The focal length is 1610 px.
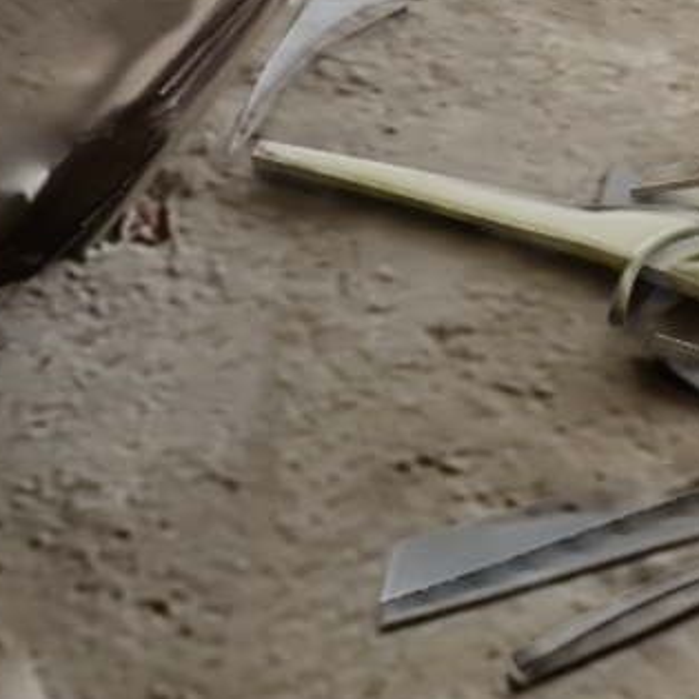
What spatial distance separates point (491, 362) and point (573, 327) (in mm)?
45

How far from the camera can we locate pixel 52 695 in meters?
0.659

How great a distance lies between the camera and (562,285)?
78.8cm

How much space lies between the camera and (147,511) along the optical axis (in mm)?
721

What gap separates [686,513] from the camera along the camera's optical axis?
0.679 metres

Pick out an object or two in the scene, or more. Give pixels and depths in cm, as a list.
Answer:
- pale offcut [307,32]: 96.1 cm

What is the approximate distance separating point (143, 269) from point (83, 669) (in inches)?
9.43

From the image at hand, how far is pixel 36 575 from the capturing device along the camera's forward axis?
2.308 ft

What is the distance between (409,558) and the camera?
67.4 centimetres

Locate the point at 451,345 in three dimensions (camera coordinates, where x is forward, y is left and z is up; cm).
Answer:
(76.9, -4.9, 0.2)

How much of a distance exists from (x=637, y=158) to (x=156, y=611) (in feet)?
1.160

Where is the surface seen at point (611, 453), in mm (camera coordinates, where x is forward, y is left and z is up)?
(708, -115, -46)

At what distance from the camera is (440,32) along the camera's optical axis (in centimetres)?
95.7

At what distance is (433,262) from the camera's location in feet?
2.666
